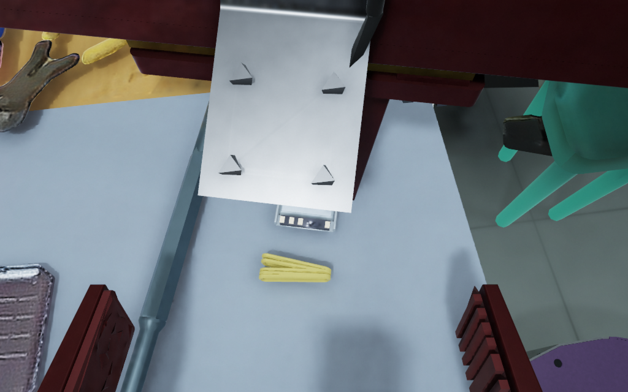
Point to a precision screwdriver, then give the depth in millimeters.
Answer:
(170, 259), 156 millimeters

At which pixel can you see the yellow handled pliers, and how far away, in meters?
[11, 108], 0.184 meters

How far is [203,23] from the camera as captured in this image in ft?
0.279

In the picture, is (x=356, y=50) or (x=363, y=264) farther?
(x=363, y=264)

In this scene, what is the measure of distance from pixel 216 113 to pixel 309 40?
21 millimetres

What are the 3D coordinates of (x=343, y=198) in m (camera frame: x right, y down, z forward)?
(0.005, 0.000, 0.075)

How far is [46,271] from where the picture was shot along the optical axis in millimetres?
160

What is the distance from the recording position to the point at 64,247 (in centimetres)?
16.8

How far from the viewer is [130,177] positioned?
181 mm

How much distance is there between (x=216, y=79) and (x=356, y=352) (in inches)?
4.35

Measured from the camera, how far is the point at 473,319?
0.368 feet

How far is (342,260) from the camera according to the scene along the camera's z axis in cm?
16.6

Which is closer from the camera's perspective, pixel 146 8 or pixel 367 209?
pixel 146 8

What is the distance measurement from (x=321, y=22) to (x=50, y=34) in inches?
7.23

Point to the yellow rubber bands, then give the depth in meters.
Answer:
(305,269), 0.156 meters

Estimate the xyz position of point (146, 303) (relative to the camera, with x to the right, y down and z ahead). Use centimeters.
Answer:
(-5.7, 3.7, 15.0)

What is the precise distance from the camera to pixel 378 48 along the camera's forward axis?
8.5 centimetres

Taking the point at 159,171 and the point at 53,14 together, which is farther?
the point at 159,171

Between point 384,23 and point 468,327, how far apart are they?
8.1cm

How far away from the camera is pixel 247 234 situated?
17.0cm
